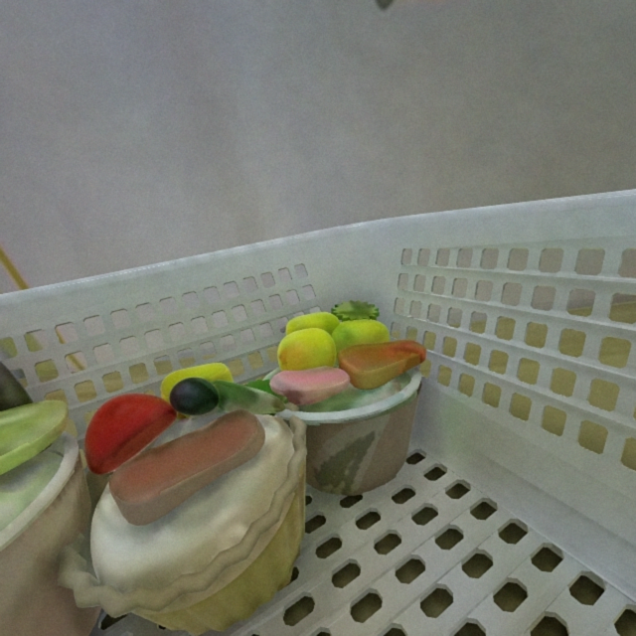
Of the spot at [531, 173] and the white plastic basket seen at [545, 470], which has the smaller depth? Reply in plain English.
The white plastic basket seen at [545, 470] sits closer.

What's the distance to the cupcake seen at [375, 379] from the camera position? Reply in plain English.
Looks like 11.9 cm.

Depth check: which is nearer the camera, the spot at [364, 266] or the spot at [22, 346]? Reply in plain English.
The spot at [22, 346].

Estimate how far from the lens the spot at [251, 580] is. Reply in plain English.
Somewhere near 8.7 cm.

